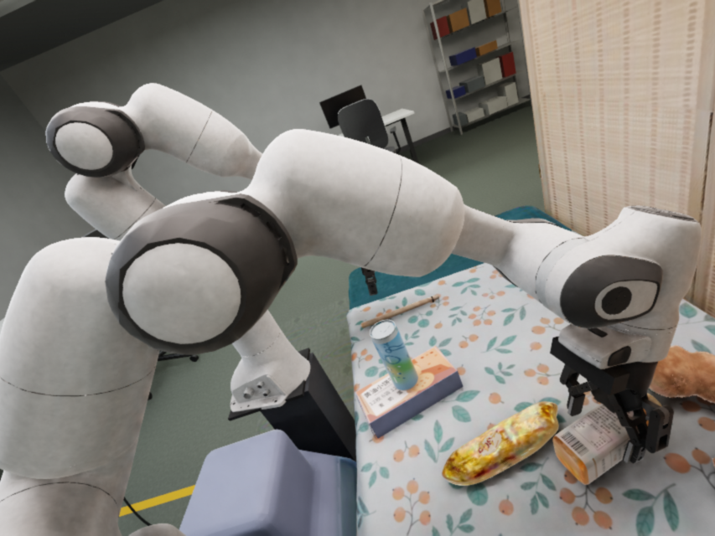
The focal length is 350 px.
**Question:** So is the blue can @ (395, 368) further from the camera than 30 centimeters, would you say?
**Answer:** Yes

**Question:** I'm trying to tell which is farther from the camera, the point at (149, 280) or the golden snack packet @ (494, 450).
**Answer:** The golden snack packet @ (494, 450)

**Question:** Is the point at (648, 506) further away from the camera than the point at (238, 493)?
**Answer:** No

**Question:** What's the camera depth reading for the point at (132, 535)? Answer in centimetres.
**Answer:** About 44.5 centimeters

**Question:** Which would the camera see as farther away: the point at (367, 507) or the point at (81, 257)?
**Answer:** The point at (367, 507)

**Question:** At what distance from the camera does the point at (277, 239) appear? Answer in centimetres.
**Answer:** About 25.8 centimeters

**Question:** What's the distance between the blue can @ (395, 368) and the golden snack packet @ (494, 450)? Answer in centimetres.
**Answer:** About 21.3 centimeters

